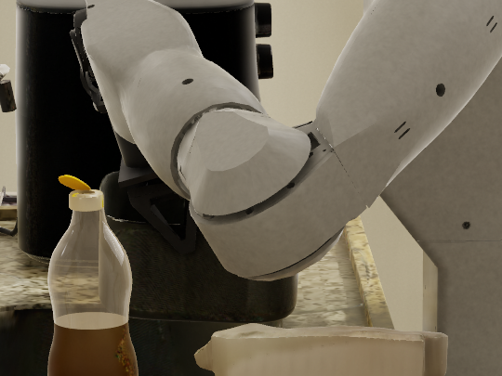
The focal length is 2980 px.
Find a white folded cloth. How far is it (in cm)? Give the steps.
Location: (389, 348)
Edges: (194, 356), (447, 354)
Span in the image = √((447 - 194)² + (356 - 354)²) = 253 px
True span ≈ 19.9 cm
Distance = focal length × true span / span in the image = 2980 × 19.9 / 253 = 234.4 cm
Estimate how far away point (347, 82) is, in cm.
239.1
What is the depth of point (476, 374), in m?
2.84
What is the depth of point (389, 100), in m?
2.38
